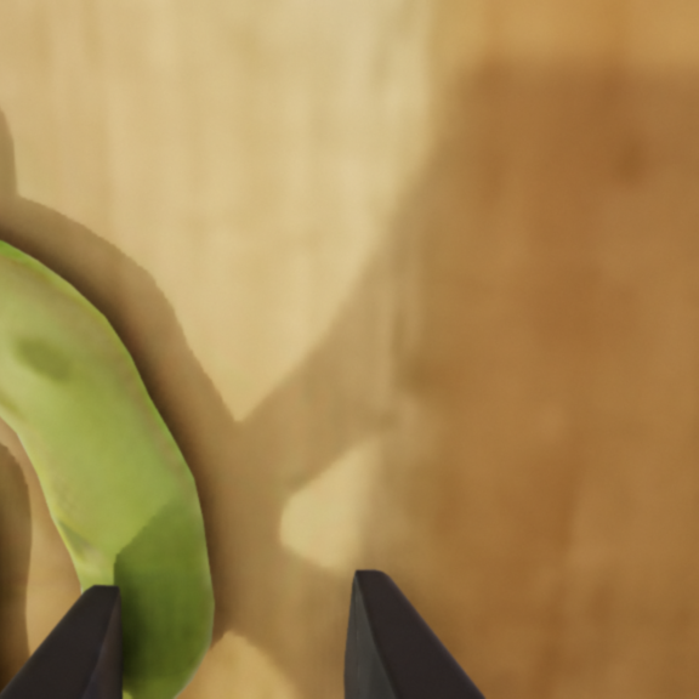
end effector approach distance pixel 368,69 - 2 centimetres
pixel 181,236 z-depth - 11 centimetres
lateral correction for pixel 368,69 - right
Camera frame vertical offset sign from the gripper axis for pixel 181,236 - up
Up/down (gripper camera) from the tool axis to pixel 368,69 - up
